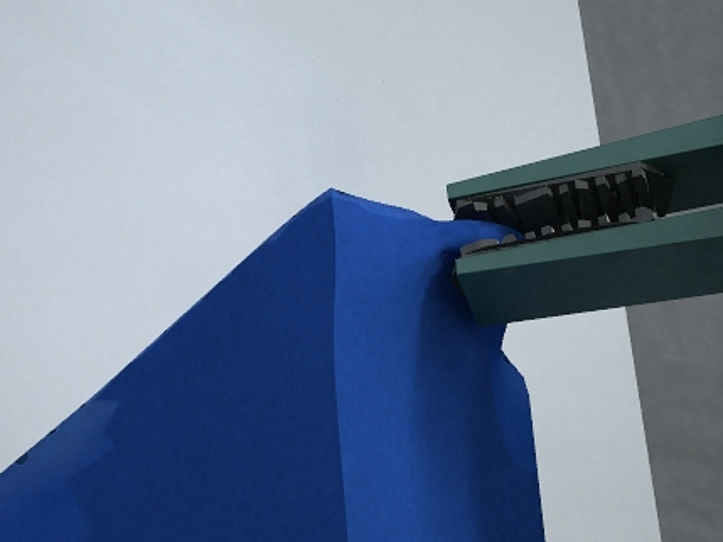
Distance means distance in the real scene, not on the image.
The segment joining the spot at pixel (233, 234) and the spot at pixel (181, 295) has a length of 0.04 m.
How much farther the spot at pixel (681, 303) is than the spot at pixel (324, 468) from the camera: 2.00 m.
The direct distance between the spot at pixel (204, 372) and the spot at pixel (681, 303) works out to 1.96 m.
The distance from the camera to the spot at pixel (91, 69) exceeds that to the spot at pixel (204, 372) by 0.68 m.
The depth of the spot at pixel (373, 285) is 0.91 m.
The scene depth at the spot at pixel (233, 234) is 1.63 m.
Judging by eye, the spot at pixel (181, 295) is 1.60 m from the camera.
